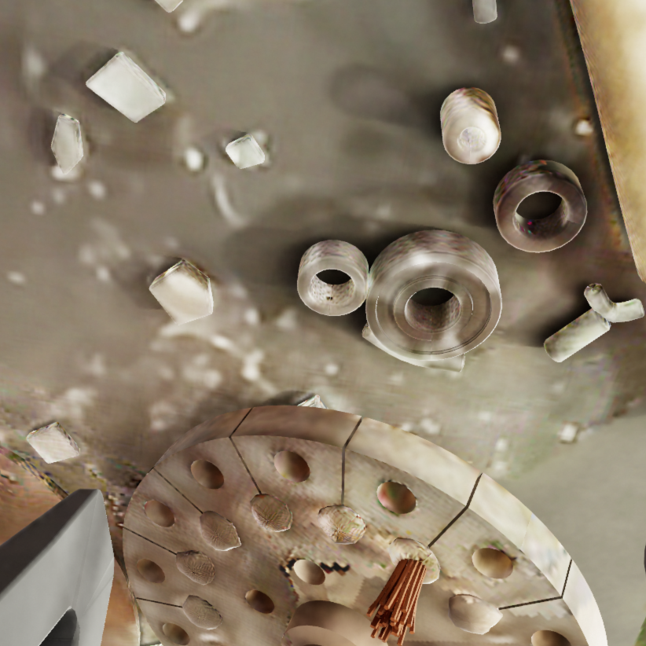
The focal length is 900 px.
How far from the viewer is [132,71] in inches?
7.07

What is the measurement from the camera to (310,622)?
22.8 centimetres

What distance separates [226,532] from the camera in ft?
0.759

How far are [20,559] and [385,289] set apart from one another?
12.1 cm

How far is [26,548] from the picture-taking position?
0.096 m

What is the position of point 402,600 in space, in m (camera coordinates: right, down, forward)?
(0.018, 0.061, 0.198)

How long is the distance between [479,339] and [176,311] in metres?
0.071

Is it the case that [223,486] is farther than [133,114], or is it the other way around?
[223,486]

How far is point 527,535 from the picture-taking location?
20.0 cm

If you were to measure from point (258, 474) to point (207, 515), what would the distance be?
0.025m

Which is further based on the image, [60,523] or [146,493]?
[146,493]

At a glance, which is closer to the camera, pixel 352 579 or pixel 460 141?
pixel 460 141

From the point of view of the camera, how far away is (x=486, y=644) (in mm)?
216

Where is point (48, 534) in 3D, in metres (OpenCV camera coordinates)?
(-0.030, 0.023, 0.099)

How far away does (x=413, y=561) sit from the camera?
0.207 metres

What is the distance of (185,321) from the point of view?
0.215 m

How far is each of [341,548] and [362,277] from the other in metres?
0.068

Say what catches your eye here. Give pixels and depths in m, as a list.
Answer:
- metal collar (354, 267): 0.199 m
- bearing (431, 334): 0.207 m
- small metal cylinder (462, 112): 0.173 m
- dark metal bushing (521, 178): 0.186 m
